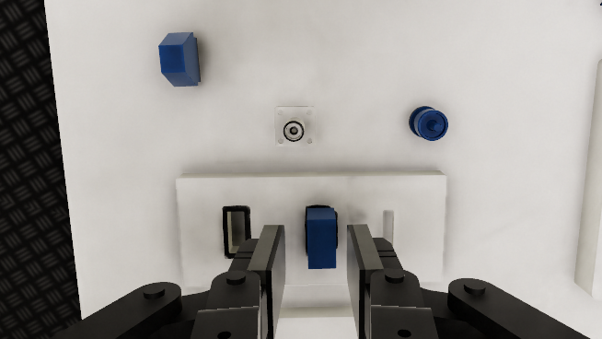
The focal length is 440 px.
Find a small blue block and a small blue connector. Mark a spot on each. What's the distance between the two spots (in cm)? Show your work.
Small blue block: pixel (175, 56), depth ≈ 15.9 cm
Small blue connector: pixel (433, 121), depth ≈ 17.8 cm
Difference across the image ≈ 10.1 cm
Depth difference = 17.8 - 15.9 = 1.9 cm
Straight-line distance = √(difference across the image² + depth difference²) = √(10.1² + 1.9²) = 10.3 cm
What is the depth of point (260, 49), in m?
0.18
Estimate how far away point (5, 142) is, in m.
0.20
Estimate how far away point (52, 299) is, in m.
0.21
